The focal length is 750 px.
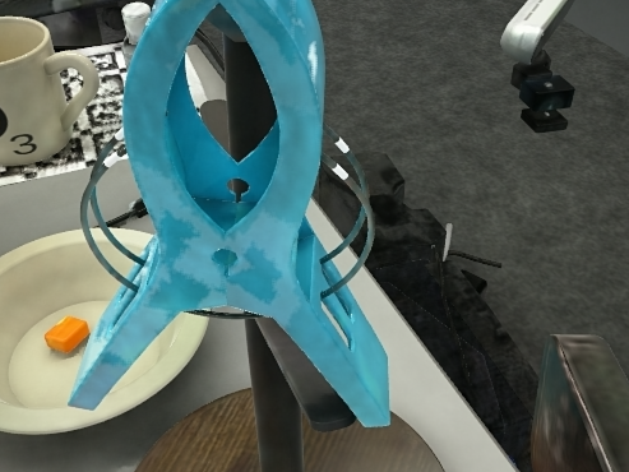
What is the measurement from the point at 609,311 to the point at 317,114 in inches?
59.07

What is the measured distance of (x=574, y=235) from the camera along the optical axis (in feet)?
5.454

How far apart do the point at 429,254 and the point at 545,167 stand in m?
0.650

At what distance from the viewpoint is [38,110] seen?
602 millimetres

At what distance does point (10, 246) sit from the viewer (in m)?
0.546

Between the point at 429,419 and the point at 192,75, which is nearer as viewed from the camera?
the point at 429,419

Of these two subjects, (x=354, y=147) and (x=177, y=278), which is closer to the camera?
(x=177, y=278)

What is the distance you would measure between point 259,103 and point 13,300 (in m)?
0.338

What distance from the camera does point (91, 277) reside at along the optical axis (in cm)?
50.3

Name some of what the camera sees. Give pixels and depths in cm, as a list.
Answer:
- blue peg [183,258]: 14.7 cm
- small orange toy [59,333]: 46.6 cm
- beige mug [8,93]: 58.0 cm

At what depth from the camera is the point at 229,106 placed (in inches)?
8.21

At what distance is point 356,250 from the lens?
1.412 meters

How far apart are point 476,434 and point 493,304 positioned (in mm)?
1111

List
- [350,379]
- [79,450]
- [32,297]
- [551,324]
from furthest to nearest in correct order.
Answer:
[551,324]
[32,297]
[79,450]
[350,379]

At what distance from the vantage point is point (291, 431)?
306 millimetres

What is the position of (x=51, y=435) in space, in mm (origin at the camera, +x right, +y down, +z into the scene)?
(-147, 112, 430)

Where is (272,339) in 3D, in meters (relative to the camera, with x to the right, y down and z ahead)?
(-0.013, 0.032, 0.233)

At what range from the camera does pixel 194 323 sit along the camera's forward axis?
441 millimetres
